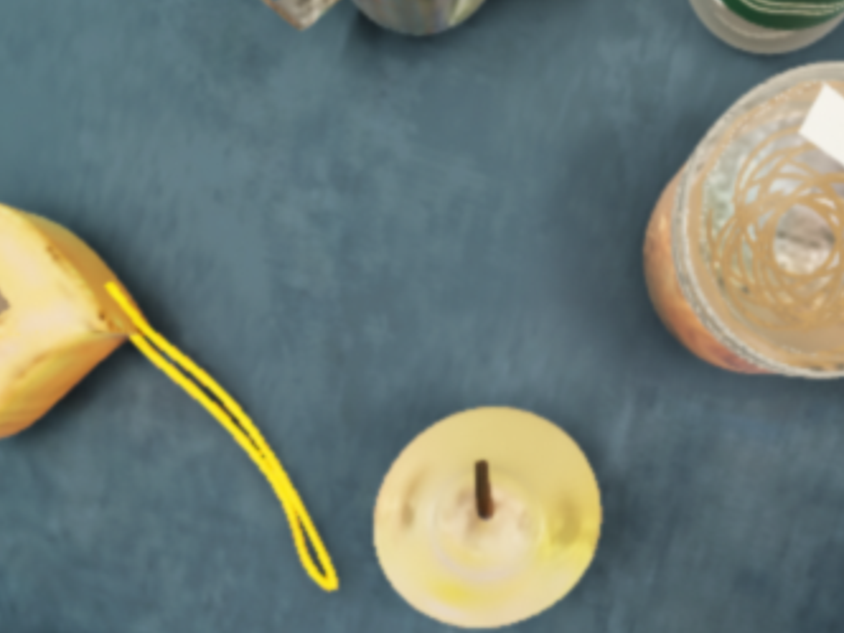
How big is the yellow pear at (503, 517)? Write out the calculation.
True size ≈ 6.7 cm
Endpoints: (374, 517), (599, 517)
Size in pixels = 599 − 374 = 225 px
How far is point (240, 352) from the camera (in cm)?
25.9
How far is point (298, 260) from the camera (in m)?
0.256
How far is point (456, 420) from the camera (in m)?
0.219
